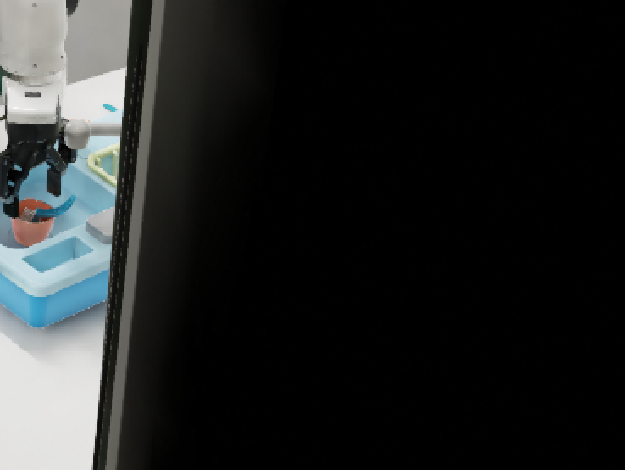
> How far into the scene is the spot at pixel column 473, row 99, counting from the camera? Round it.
~2.7 m
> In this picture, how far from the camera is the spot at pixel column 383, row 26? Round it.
~2.6 m
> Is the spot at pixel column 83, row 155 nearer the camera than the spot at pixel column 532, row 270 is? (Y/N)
N
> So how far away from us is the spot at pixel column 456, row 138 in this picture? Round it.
~2.7 m
